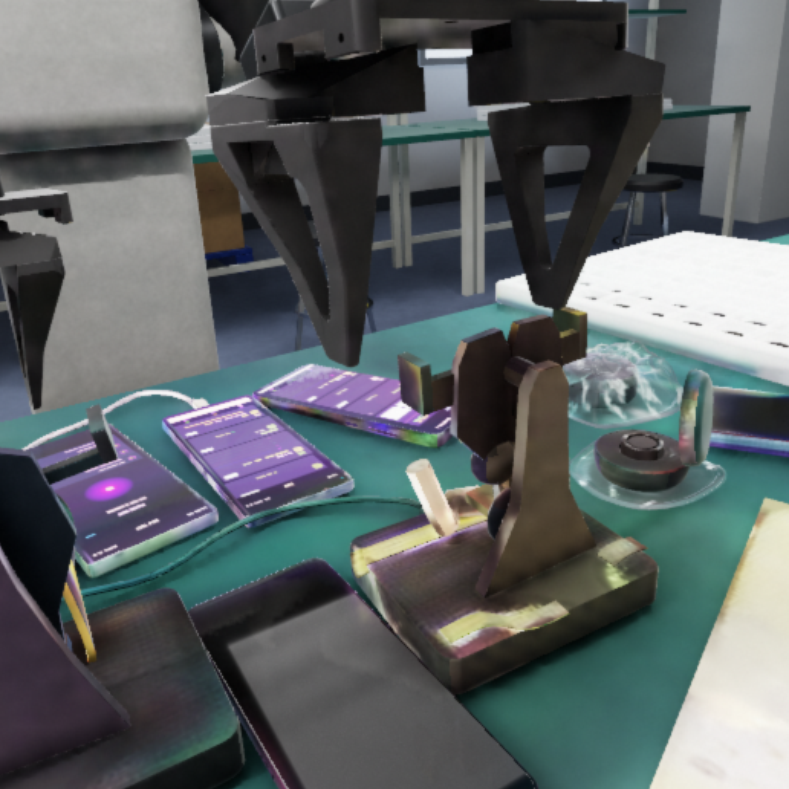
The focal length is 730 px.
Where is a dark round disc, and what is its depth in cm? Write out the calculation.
Pixel: (696, 448)
Edge pixels: (611, 481), (712, 406)
Apparent span = √((712 - 611)² + (481 - 406)²) = 126 px
Physical span ≈ 7.0 cm
Distance from the camera = focal length × physical span / apparent span = 730 × 7.0 / 126 = 40.6 cm
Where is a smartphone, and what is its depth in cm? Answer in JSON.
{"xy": [286, 464], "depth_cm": 45.6}
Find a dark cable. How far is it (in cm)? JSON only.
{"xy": [103, 589], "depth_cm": 35.0}
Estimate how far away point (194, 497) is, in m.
0.421
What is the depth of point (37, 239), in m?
0.317
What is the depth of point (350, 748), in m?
0.260
